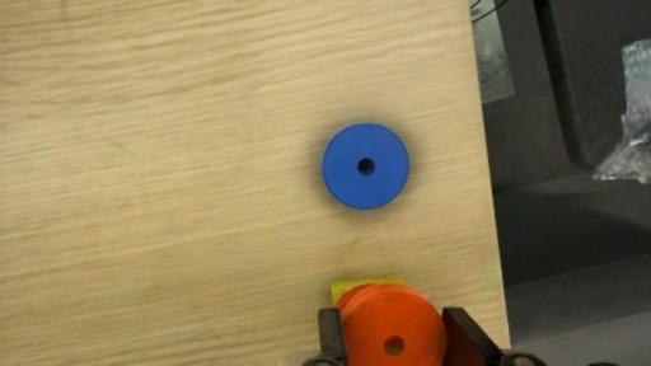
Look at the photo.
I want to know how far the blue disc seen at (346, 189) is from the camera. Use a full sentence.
The photo places the blue disc seen at (346, 189) at a depth of 19.7 centimetres.
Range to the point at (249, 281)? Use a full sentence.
Relative to the camera, the point at (249, 281) sits at a depth of 21.3 centimetres.
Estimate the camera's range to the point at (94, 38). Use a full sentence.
In this image, the depth of the point at (94, 38) is roughly 19.5 centimetres.
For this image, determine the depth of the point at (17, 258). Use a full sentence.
The camera is separated from the point at (17, 258) by 20.7 centimetres.
